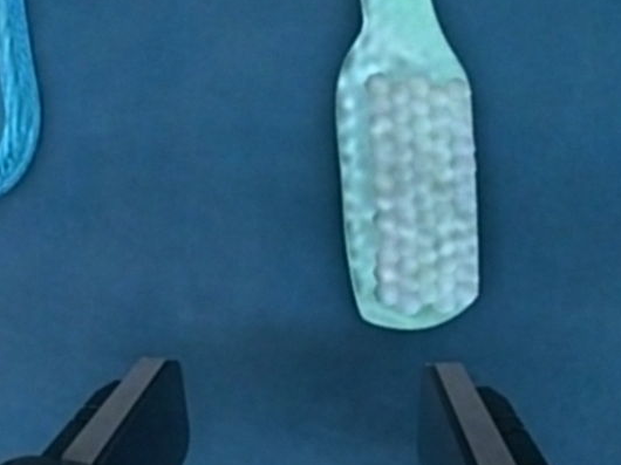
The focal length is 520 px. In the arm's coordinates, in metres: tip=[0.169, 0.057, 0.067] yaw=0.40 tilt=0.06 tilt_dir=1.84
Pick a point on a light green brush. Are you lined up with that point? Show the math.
Light green brush: at (413, 216)
Where the gripper would land: (309, 328)
Error right in the image ≈ 0.025 m
Error up in the image ≈ 0.034 m
Image right, in the arm's axes = (cos(yaw), sin(yaw)) = (cos(0.40), sin(0.40)) = (0.921, 0.389)
Image up, in the arm's axes = (-sin(yaw), cos(yaw)) = (-0.389, 0.921)
Move = error right × image right + error up × image up = 0.025 × (0.921, 0.389) + 0.034 × (-0.389, 0.921) = (0.010, 0.041) m
Goal = tip + move = (0.169, 0.057) + (0.010, 0.041) = (0.179, 0.098) m
Length of the move = √(0.010² + 0.041²) = 0.042 m
Lined up (within 0.02 m)? 0.042 ≥ 0.02, so no
